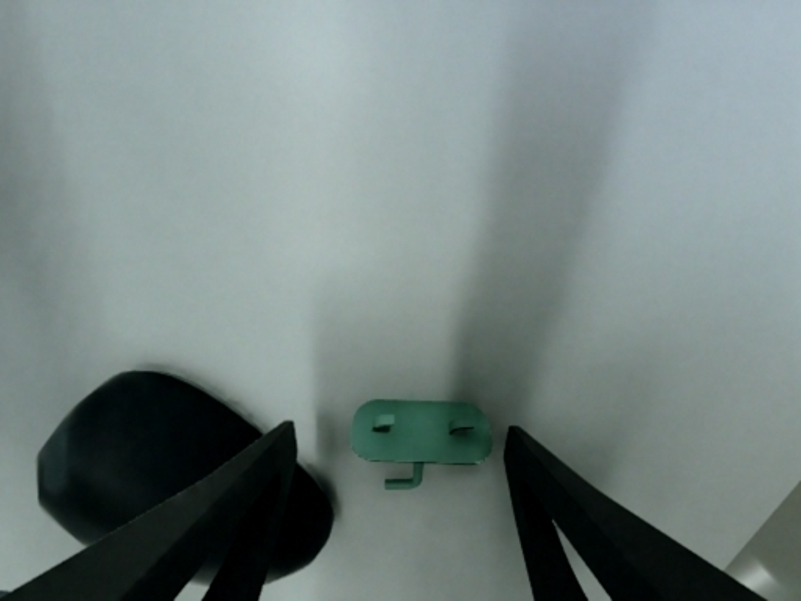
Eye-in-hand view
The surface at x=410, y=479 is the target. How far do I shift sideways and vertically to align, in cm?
right by 0.4 cm, down by 3.7 cm

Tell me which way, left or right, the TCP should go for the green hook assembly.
right

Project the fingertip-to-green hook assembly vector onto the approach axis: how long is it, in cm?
around 0.6 cm

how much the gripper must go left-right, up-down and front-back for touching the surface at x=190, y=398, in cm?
left by 7.2 cm, up by 0.6 cm, forward by 1.0 cm

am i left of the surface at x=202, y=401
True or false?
false

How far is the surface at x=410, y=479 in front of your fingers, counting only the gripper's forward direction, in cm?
around 1.5 cm

